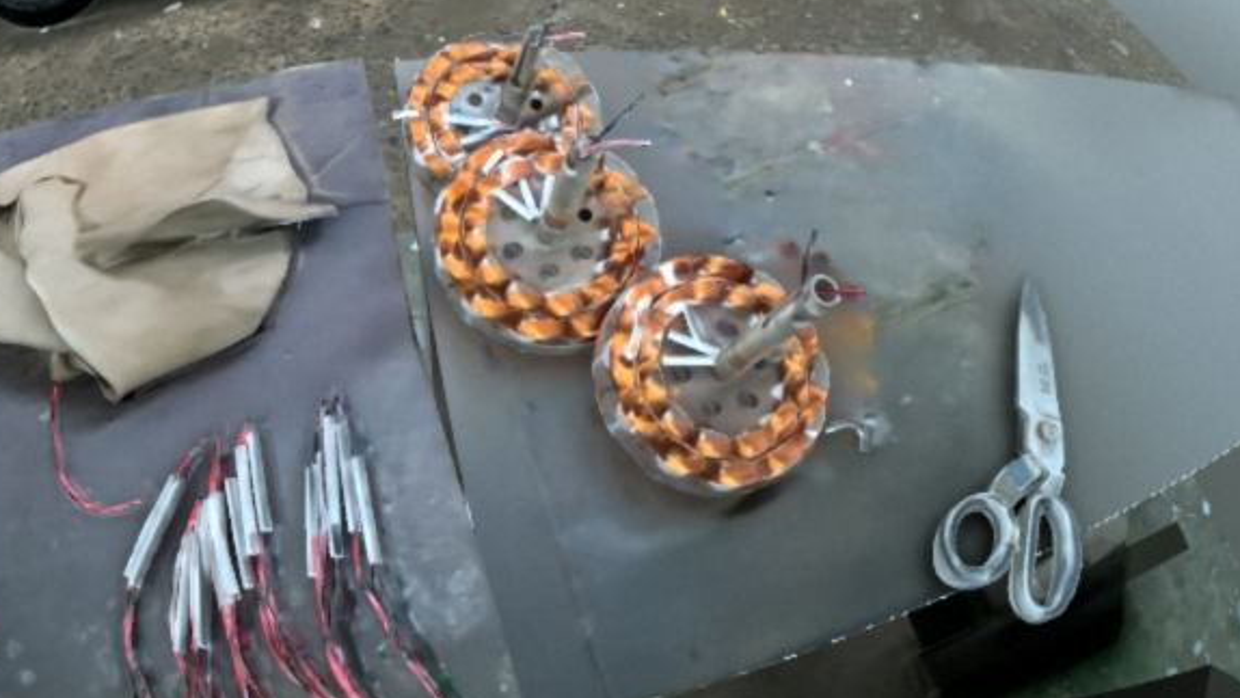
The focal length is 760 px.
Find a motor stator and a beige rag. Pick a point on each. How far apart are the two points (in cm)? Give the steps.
Motor stator: at (742, 424), depth ≈ 35.8 cm
Beige rag: at (152, 266), depth ≈ 31.5 cm
Gap across the image ≈ 29.3 cm
Depth gap = 35.8 - 31.5 = 4.3 cm
Distance = sqrt(gap across the image^2 + depth gap^2) = sqrt(29.3^2 + 4.3^2) = 29.6 cm
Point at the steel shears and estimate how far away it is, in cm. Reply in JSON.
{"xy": [1029, 405], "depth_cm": 42.3}
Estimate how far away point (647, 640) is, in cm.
32.1
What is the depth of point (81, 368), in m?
0.300
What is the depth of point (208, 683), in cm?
23.9
